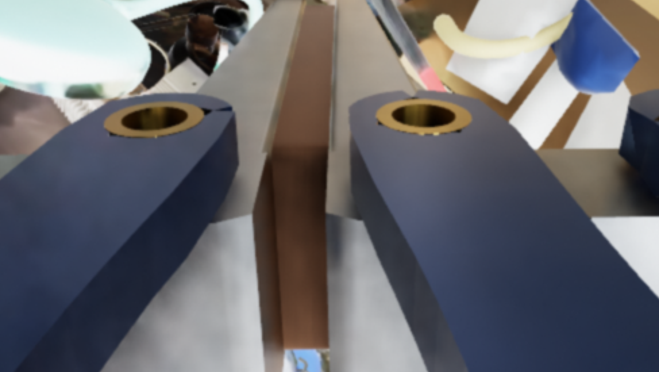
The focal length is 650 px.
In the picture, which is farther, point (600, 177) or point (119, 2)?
point (119, 2)

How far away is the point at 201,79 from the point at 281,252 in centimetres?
63.6

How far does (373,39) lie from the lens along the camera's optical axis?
0.07 m

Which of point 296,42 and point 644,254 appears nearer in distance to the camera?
point 644,254

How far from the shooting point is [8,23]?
245 millimetres

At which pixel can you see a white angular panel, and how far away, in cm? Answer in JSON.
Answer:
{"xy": [519, 8], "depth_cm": 47.1}

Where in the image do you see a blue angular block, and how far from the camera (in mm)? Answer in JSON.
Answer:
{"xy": [593, 49], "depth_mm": 411}

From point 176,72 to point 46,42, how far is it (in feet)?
1.40

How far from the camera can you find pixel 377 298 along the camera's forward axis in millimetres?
41

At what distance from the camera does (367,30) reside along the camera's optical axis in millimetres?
79

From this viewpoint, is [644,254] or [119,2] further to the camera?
[119,2]

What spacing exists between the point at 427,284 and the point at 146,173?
17 mm

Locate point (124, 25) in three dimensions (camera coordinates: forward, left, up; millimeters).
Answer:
(296, 92, 72)

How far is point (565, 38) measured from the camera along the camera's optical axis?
0.44m

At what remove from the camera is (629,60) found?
424 millimetres

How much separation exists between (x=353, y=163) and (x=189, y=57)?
66.5 cm

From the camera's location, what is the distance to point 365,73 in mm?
64

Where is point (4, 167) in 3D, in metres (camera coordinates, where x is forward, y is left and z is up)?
(0.046, 0.022, 0.001)

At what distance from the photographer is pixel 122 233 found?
1.14 inches
